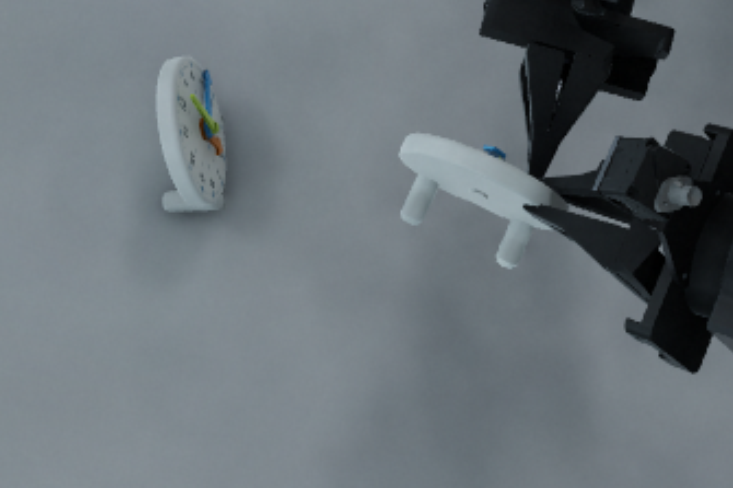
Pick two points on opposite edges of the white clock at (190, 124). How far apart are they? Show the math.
Physical span ~ 9.3 cm
Edges: (186, 57), (195, 209)
Span in pixels = sqrt((195 - 186)**2 + (209 - 57)**2) = 152 px
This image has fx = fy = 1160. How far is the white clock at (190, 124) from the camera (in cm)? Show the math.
Depth = focal length * physical span / span in pixels = 1160 * 9.3 / 152 = 71.0 cm
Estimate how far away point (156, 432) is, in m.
0.663
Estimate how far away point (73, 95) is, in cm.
76.2
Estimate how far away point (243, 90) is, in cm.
78.6
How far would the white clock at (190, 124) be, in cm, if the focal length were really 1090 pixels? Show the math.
Depth = focal length * physical span / span in pixels = 1090 * 9.3 / 152 = 66.7 cm
